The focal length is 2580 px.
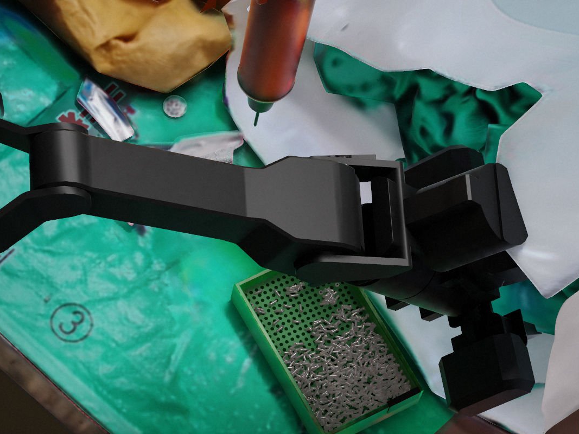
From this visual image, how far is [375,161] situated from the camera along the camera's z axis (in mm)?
1690

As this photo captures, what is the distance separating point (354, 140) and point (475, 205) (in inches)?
12.65

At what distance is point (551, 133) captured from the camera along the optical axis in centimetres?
170.3

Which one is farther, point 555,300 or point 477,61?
point 555,300

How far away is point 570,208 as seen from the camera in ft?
5.557

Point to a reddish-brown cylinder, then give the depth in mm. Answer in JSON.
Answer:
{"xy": [259, 73], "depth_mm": 1763}

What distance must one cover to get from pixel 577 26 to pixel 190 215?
0.306m

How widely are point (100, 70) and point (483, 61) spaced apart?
0.346 m

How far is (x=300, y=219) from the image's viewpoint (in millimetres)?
1642

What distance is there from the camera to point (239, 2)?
73.40 inches

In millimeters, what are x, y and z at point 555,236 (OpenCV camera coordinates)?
(174, 13, 1689)

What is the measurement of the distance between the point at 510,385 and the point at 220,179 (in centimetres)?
26.8

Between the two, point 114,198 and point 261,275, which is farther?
point 261,275

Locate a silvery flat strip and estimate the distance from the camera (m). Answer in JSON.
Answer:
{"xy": [90, 91], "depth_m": 1.951}

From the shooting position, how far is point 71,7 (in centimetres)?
191.6

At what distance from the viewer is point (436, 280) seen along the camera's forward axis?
5.703ft

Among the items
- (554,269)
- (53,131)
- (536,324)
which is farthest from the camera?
(536,324)

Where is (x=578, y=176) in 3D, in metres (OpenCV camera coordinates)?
(0.191, -0.027, 1.698)

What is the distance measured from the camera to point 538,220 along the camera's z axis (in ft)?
5.542
